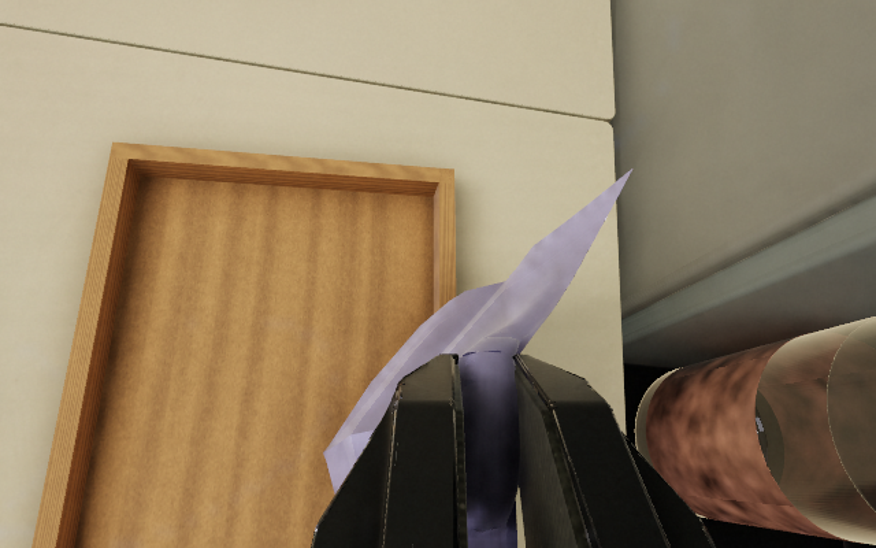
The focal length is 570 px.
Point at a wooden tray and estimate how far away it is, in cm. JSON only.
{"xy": [186, 162], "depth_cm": 26.3}
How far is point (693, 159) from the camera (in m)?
0.267
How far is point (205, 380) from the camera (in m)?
0.251
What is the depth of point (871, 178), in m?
0.173
